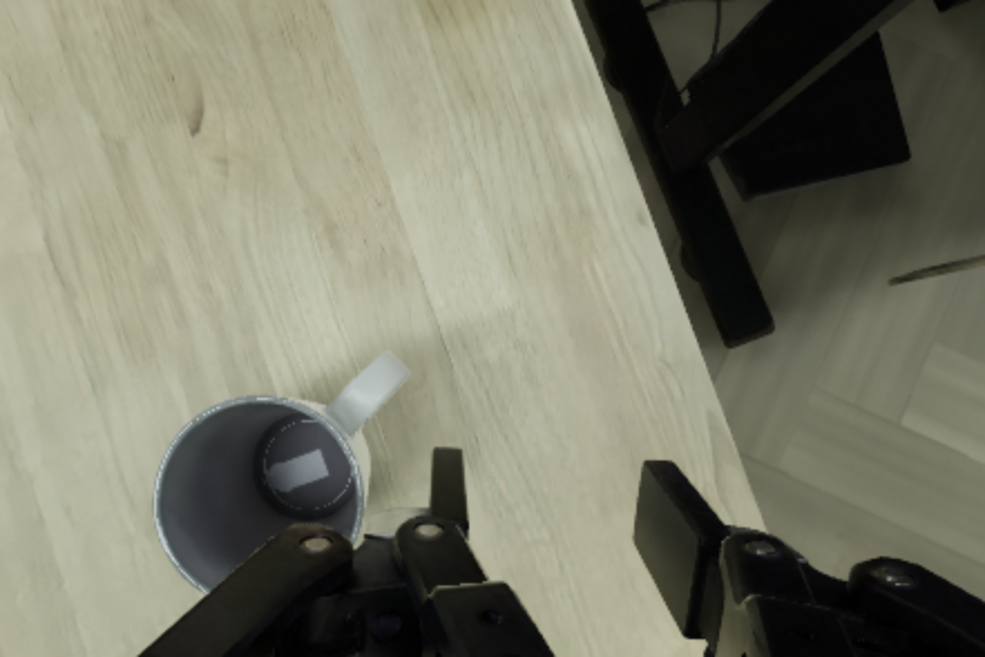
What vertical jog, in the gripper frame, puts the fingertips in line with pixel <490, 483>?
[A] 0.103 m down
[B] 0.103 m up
A
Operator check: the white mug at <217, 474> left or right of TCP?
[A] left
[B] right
A
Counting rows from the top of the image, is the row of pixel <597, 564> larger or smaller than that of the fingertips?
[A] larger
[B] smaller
A
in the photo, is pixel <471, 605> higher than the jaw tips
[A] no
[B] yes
A
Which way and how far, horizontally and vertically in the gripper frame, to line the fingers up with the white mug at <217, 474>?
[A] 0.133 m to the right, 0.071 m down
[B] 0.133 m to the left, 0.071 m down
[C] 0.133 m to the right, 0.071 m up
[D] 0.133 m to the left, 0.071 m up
B
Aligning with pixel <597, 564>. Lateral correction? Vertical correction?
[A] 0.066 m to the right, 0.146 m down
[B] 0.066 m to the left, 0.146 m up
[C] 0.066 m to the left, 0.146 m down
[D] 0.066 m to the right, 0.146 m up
A
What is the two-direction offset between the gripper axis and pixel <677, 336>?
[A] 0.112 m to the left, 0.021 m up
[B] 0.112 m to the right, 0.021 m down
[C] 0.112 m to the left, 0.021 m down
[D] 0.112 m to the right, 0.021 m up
B
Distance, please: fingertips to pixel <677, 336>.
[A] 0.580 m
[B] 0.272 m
B
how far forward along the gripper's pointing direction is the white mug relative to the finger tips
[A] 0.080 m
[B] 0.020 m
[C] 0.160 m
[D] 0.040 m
C
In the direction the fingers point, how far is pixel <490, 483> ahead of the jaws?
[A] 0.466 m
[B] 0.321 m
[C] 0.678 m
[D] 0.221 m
D
